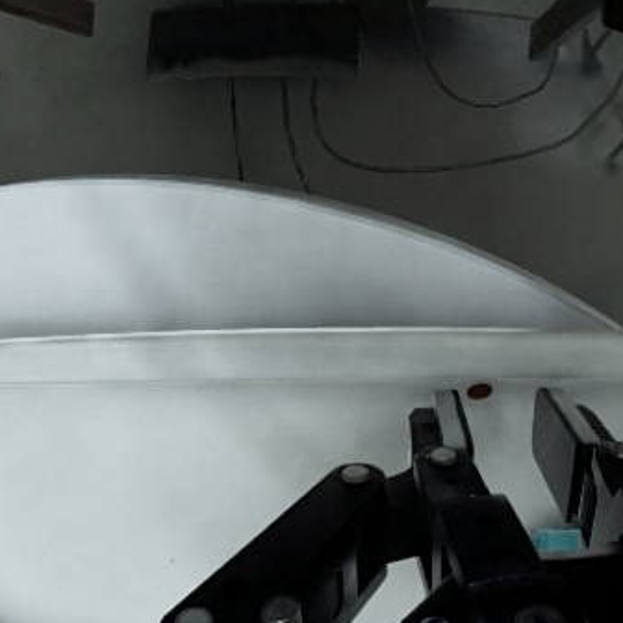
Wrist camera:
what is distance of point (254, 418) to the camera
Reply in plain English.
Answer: It's 19.3cm away.
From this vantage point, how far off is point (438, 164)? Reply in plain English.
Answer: I'd estimate 86.8cm.
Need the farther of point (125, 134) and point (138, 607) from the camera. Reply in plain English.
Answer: I'd go with point (125, 134).
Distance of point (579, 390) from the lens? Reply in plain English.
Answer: Close to 17.9cm.
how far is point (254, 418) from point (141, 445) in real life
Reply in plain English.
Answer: Somewhere around 4.3cm.
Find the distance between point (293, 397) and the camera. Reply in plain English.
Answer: 19.0cm.
